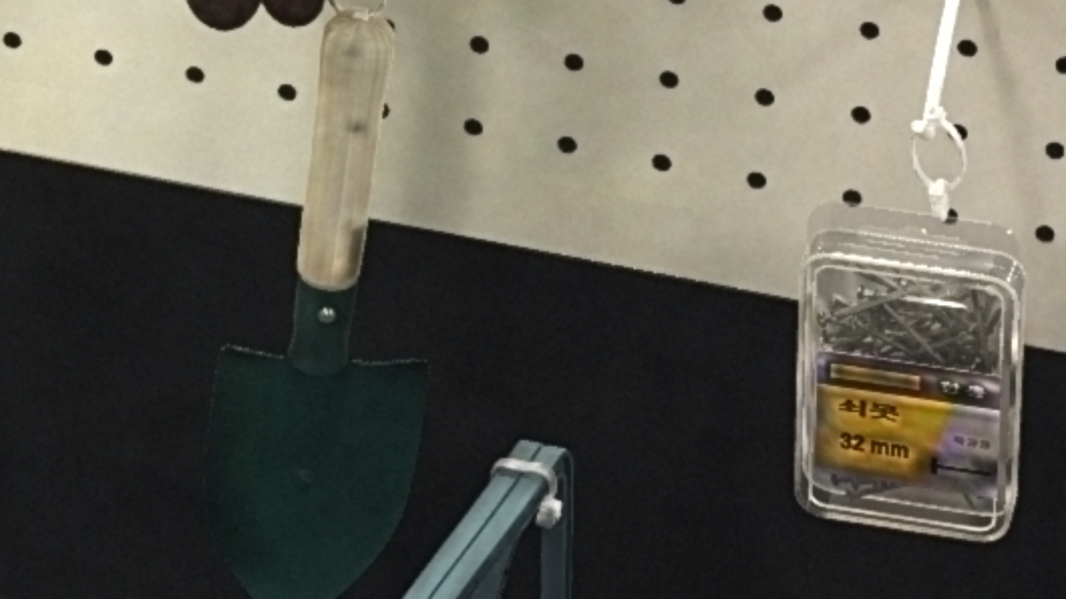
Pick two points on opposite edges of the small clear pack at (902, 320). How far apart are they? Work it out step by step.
Physical span ≈ 6.4 cm
Edge pixels: (798, 316), (1023, 326)
Span in the image = sqrt((1023 - 798)^2 + (326 - 316)^2) = 225 px
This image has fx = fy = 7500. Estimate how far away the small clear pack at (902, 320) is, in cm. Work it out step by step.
Depth = focal length * physical span / span in the image = 7500 * 6.4 / 225 = 213.3 cm
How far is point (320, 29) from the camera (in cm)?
225.3
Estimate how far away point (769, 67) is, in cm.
221.3
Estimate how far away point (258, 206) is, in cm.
236.8
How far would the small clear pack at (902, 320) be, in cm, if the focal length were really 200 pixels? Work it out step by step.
Depth = focal length * physical span / span in the image = 200 * 6.4 / 225 = 5.7 cm
